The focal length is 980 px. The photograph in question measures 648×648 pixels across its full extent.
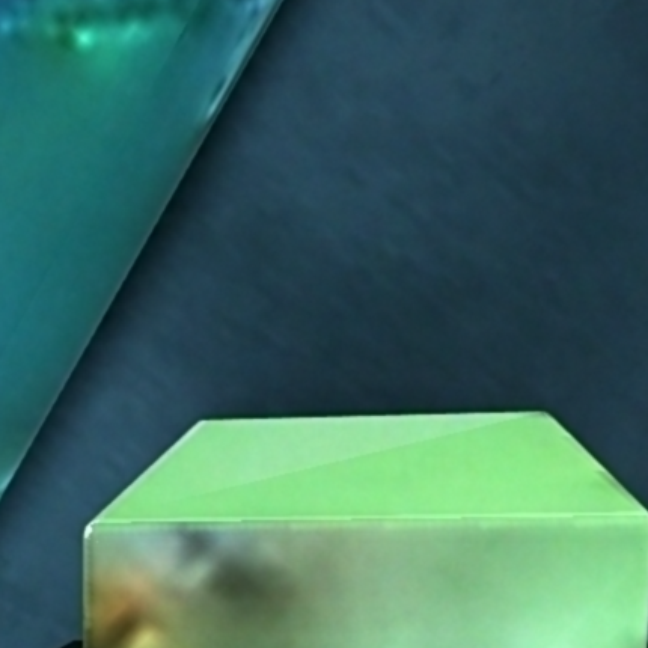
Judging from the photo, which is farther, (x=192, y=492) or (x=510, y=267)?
(x=510, y=267)

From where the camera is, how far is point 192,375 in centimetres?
20.9

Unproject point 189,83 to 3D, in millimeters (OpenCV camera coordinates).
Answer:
(-23, -40, 166)

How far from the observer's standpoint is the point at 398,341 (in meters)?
0.207

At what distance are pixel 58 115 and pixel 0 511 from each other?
96 millimetres

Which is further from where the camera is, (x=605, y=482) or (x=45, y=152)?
(x=45, y=152)

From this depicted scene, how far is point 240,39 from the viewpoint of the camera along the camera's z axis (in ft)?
0.561

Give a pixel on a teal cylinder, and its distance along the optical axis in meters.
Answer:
(5, 300), 0.164 meters

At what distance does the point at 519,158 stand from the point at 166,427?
0.093 m

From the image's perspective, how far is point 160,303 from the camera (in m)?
0.207

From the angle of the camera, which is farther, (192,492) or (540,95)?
(540,95)

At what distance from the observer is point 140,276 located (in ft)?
0.679

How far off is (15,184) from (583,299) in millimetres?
115

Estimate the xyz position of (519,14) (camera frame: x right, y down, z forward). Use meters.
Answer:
(0.040, -0.063, 0.200)

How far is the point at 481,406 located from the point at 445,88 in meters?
0.067

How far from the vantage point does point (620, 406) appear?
0.207 metres

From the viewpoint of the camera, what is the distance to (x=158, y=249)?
0.677ft

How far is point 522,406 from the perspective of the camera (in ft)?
0.681
